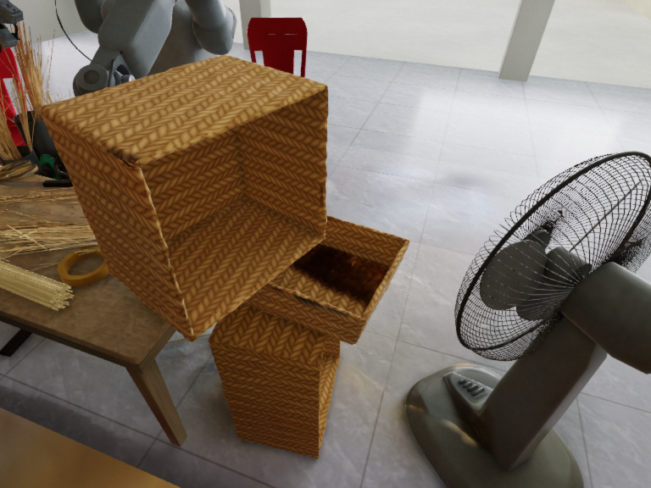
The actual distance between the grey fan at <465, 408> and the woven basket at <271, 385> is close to 49 cm.
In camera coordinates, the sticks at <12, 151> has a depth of 133 cm.
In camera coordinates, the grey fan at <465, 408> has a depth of 95 cm.
